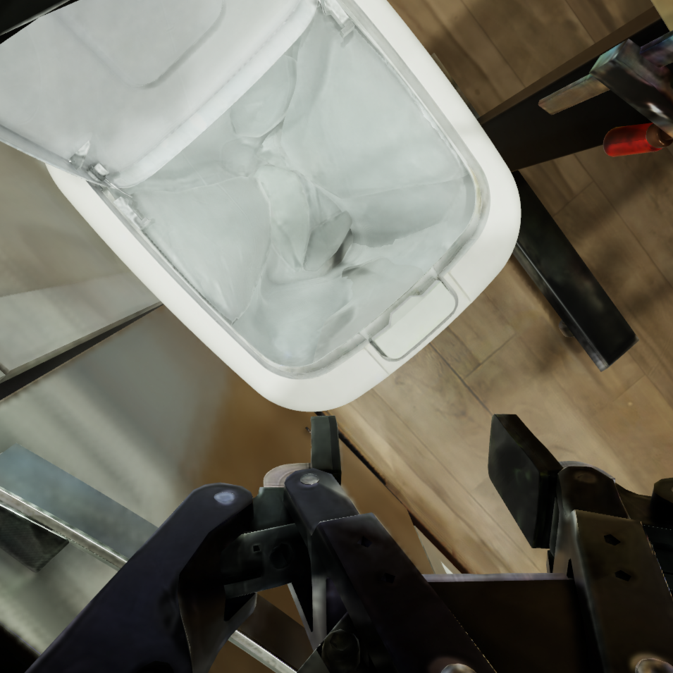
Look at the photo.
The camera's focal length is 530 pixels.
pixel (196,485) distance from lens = 42.5 cm
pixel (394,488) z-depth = 114.4 cm
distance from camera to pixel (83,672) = 7.0 cm
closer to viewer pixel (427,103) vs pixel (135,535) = pixel (135,535)
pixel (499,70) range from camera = 100.2 cm
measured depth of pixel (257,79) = 48.4 cm
